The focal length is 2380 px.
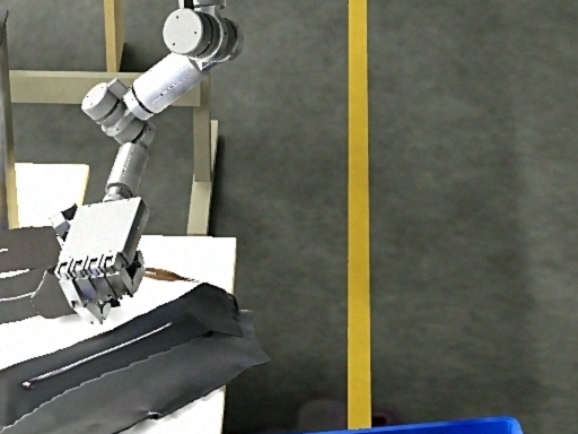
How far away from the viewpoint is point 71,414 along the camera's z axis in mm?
3708

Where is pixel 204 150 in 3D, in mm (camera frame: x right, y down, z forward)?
(-194, -153, 5499)

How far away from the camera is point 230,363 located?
3834 mm

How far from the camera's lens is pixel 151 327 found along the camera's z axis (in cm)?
390.6

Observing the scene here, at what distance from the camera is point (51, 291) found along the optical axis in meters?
3.958

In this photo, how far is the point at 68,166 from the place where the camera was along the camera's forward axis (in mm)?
4850

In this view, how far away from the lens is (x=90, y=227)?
3.866m

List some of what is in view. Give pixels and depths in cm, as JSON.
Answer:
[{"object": "black zipper panel", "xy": [34, 286], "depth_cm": 400.9}]

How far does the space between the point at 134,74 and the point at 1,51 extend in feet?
4.205

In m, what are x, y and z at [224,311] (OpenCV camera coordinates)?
(-0.108, 0.157, 3.960)

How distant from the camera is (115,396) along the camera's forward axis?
3744 mm

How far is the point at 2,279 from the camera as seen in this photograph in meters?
4.034
